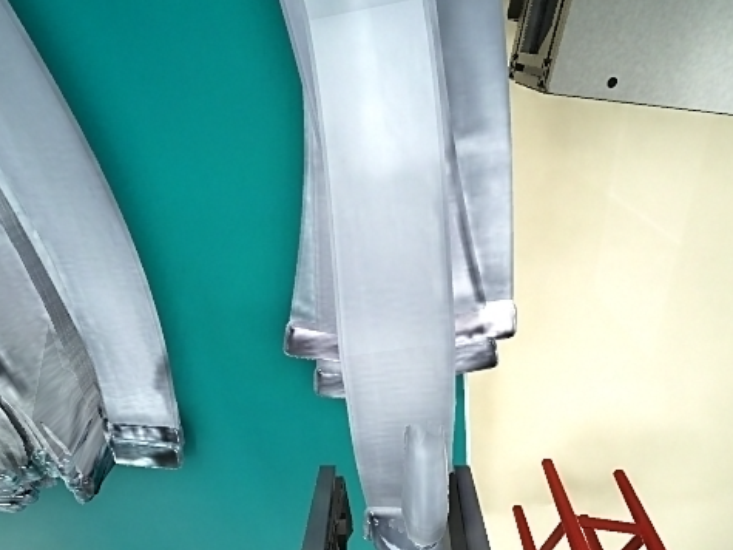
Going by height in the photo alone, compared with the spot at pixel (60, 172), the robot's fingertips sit lower.
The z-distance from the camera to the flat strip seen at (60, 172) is 10.1 cm.
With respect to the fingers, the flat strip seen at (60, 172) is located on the left.
